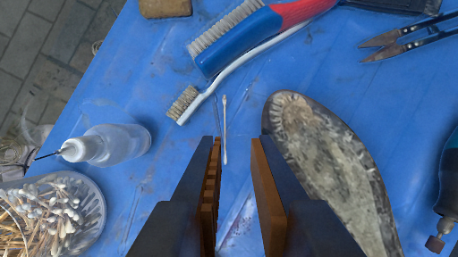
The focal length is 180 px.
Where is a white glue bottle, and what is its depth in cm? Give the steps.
Position in the image: (125, 144)
Edges: (115, 123), (120, 163)
Size in the image = sqrt((120 - 115)^2 + (163 - 123)^2) = 40 px
True size: about 3.1 cm
Distance from the camera = focal length * true size / size in the image = 180 * 3.1 / 40 = 13.9 cm
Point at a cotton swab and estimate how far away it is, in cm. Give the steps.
Position in the image: (224, 136)
Edges: (224, 94), (225, 165)
Size in the image = sqrt((225 - 224)^2 + (165 - 94)^2) = 71 px
True size: about 7.1 cm
Distance from the camera = focal length * true size / size in the image = 180 * 7.1 / 71 = 18.0 cm
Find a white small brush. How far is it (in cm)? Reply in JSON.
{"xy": [193, 107], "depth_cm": 17.7}
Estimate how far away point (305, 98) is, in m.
0.164
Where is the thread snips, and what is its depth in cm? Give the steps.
Position in the image: (388, 43)
Edges: (405, 26), (413, 49)
Size in the image = sqrt((413 - 405)^2 + (49 - 26)^2) = 24 px
True size: about 2.3 cm
Distance from the camera = focal length * true size / size in the image = 180 * 2.3 / 24 = 17.2 cm
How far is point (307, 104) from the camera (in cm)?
16.1
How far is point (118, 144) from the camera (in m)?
0.133
